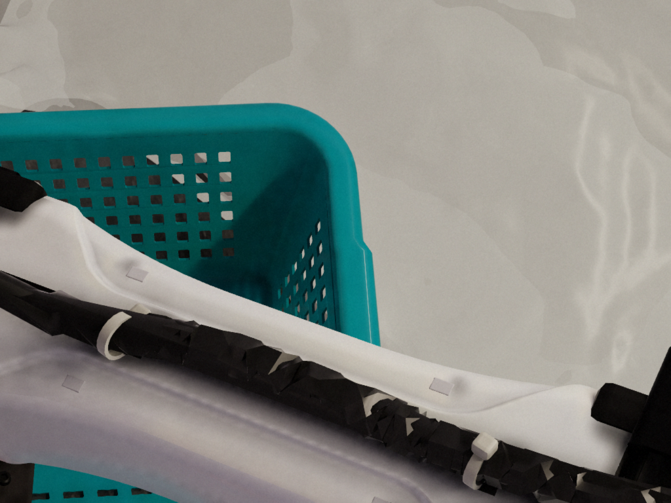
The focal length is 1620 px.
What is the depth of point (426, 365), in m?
0.39
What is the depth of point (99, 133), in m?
0.70
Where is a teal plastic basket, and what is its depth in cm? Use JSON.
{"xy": [292, 195], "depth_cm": 73.1}
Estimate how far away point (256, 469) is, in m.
0.38
